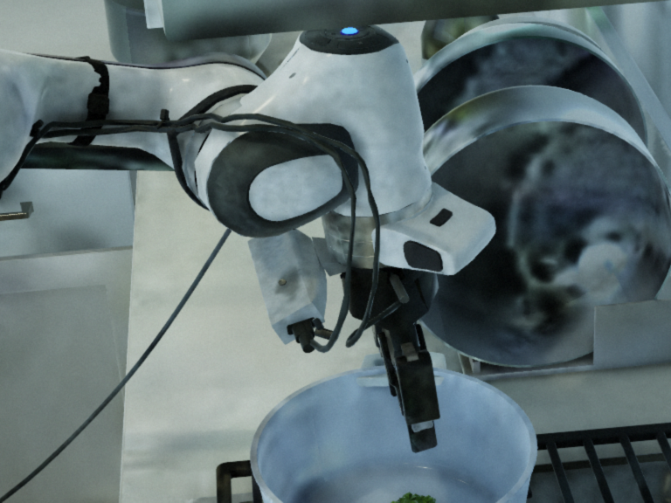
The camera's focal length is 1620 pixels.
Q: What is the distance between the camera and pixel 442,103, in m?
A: Its depth is about 1.86m.
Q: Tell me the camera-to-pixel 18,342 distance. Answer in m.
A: About 2.60m from the camera.
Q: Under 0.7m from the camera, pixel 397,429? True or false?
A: False
